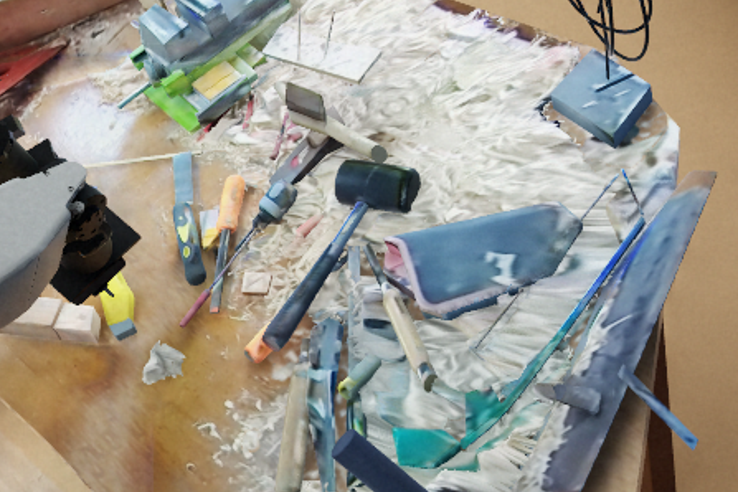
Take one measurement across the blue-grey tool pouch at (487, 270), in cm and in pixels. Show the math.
Actual size: about 10.8 cm
Opposite edges: (476, 218), (495, 305)
Apparent size = sqrt((495 - 476)^2 + (305 - 218)^2) = 89 px
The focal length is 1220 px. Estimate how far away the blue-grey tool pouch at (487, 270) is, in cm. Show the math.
Distance = focal length * actual size / apparent size = 1220 * 10.8 / 89 = 148.0 cm
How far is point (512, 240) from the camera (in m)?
1.42
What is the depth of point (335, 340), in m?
1.39
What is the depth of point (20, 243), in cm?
111.9
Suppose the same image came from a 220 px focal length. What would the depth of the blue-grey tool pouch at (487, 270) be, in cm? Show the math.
Distance = focal length * actual size / apparent size = 220 * 10.8 / 89 = 26.7 cm
